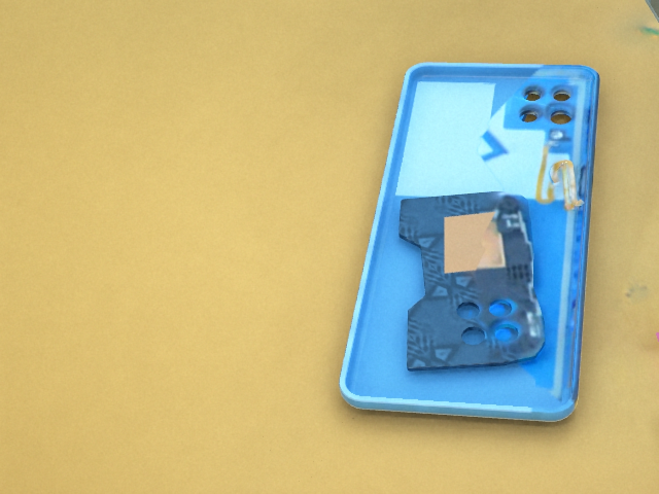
Distance of the spot at pixel (187, 184) from the lens? Answer in centimeters.
About 52.8 cm

Distance of the spot at pixel (316, 4) from the lens? Answer in centimeters.
About 59.8 cm

Distance of the spot at pixel (471, 276) from the lens? Answer in centimeters.
About 46.8 cm

Distance of the spot at pixel (153, 217) from the lens? Answer in centimeters.
About 51.8 cm

